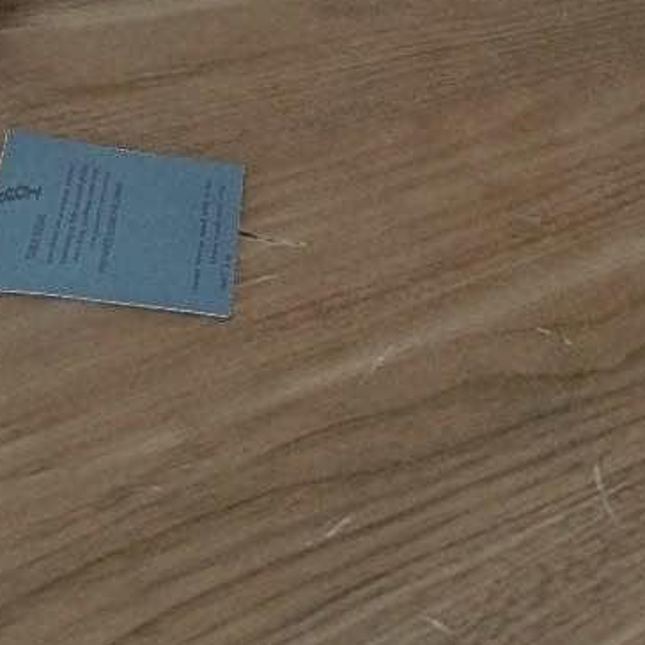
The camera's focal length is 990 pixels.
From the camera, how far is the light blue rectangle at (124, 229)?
Depth: 0.315 meters.
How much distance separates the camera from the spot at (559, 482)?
About 0.295 meters.
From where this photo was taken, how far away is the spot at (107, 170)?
I'd estimate 0.330 meters.
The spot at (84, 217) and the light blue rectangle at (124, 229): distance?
About 0.013 meters.
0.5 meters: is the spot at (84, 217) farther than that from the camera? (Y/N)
N
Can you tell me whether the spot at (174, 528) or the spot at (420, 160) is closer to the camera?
It looks like the spot at (174, 528) is nearer.
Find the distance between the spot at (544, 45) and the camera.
It's roughly 0.431 meters from the lens.
